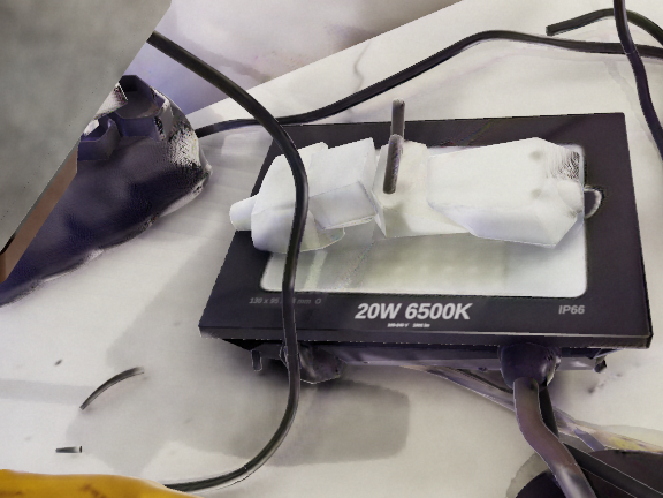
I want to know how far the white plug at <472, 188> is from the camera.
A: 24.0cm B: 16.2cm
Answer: A
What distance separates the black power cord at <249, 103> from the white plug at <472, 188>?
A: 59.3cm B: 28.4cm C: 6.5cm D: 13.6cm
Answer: C
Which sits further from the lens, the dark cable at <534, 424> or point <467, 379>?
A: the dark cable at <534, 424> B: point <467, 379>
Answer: B
